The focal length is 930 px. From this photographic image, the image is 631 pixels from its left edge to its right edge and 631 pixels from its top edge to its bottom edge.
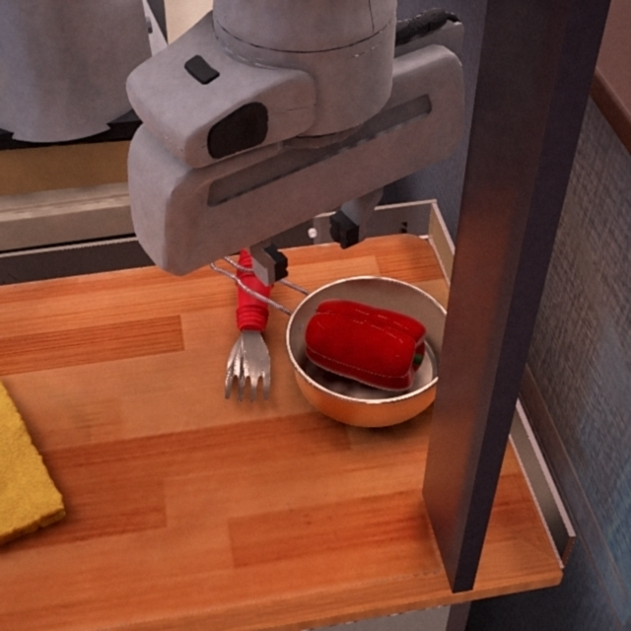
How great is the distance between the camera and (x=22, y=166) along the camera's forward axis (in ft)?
2.396

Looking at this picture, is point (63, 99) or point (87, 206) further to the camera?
point (87, 206)

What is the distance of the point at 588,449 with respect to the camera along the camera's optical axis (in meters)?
0.492

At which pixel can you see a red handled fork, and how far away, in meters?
(247, 315), 0.585 meters

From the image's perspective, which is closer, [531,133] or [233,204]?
[531,133]

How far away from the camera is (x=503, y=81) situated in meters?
0.296

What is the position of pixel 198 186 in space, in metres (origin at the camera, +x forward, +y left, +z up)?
(0.446, 0.056, 0.062)

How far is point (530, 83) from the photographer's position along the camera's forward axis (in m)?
0.274

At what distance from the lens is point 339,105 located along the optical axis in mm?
441

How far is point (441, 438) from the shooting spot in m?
0.449

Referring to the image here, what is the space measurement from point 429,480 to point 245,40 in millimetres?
240

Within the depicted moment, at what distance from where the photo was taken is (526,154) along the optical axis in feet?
0.936

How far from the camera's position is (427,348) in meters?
0.585

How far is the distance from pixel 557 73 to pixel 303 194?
25.9cm

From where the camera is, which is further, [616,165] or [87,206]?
[87,206]

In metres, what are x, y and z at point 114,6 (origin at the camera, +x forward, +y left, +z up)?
(0.680, 0.146, 0.225)

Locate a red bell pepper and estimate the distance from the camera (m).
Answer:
(349, 352), 0.540 m

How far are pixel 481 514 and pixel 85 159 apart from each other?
1.502 ft

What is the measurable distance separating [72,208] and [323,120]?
0.350 m
